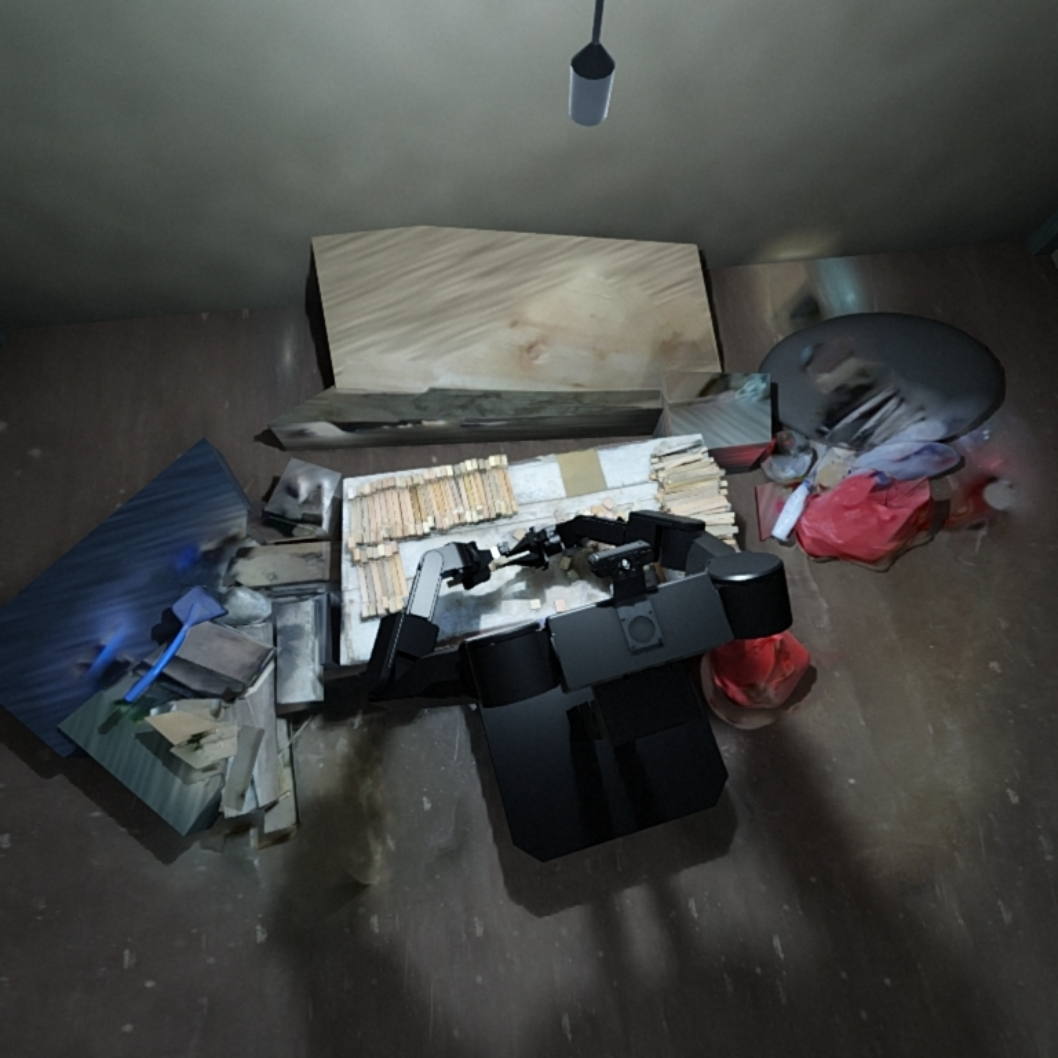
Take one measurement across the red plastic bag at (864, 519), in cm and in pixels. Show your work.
Physical size ≈ 31.1 cm
Opposite edges: (859, 561), (872, 468)
Size in pixels = √((872 − 859)² + (561 − 468)²) = 94 px
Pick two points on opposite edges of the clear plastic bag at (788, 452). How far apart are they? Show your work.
Physical size ≈ 18.3 cm
Opposite edges: (772, 480), (800, 434)
Size in pixels = √((800 − 772)² + (480 − 434)²) = 54 px
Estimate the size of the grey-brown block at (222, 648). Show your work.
Physical size ≈ 22.2 cm
Opposite edges: (185, 633), (261, 664)
Size in pixels = √((261 − 185)² + (664 − 633)²) = 82 px
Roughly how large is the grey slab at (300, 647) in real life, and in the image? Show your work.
Physical size ≈ 28.7 cm
Opposite edges: (300, 602), (300, 702)
Size in pixels = 702 − 602 = 100 px
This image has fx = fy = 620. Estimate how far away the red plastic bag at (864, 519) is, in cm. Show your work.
Distance = focal length × physical size / size in pixels = 620 × 31.1 / 94 = 205.1 cm
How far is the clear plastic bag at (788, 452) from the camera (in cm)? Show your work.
Distance = focal length × physical size / size in pixels = 620 × 18.3 / 54 = 210.1 cm
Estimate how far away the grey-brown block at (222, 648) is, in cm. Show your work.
Distance = focal length × physical size / size in pixels = 620 × 22.2 / 82 = 167.9 cm
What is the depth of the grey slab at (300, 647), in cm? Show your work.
Distance = focal length × physical size / size in pixels = 620 × 28.7 / 100 = 177.9 cm
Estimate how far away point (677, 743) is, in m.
1.71
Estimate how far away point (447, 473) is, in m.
1.77
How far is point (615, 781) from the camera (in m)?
1.68
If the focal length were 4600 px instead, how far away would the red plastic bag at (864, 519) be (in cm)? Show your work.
Distance = focal length × physical size / size in pixels = 4600 × 31.1 / 94 = 1521.9 cm
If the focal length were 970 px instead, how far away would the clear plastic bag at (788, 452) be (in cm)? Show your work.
Distance = focal length × physical size / size in pixels = 970 × 18.3 / 54 = 328.7 cm
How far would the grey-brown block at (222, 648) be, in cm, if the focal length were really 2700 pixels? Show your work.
Distance = focal length × physical size / size in pixels = 2700 × 22.2 / 82 = 731.0 cm
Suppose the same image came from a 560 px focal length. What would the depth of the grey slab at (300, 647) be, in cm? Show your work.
Distance = focal length × physical size / size in pixels = 560 × 28.7 / 100 = 160.7 cm
